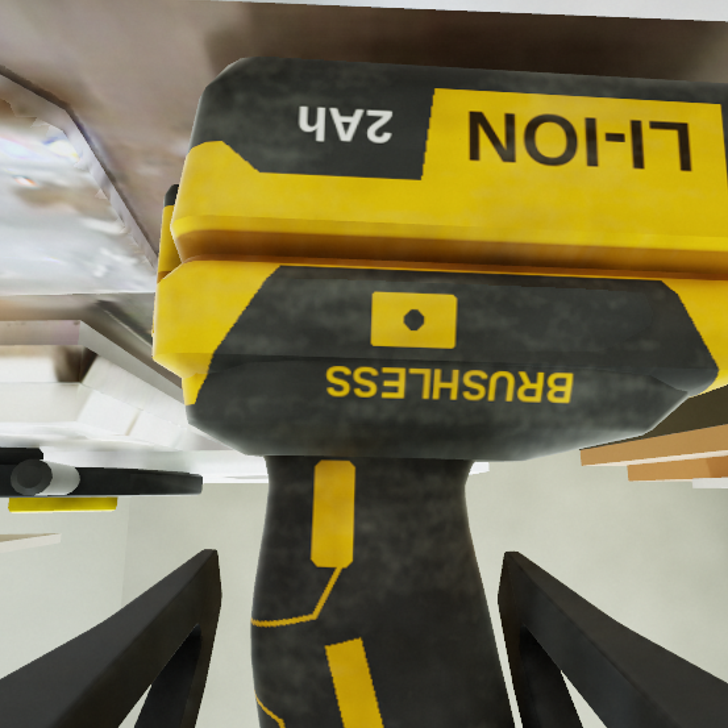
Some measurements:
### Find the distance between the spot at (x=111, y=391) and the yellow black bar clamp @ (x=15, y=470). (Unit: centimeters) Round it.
5 cm

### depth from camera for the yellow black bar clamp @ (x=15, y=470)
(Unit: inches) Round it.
The camera is 9 in from the yellow black bar clamp @ (x=15, y=470).

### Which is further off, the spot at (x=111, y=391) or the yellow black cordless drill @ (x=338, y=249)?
It's the spot at (x=111, y=391).

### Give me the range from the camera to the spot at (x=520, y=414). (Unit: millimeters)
The spot at (x=520, y=414) sits about 85 mm away.

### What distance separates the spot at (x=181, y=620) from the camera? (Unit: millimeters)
The spot at (x=181, y=620) sits about 87 mm away.

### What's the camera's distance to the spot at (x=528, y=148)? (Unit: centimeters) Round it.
8 cm or so.

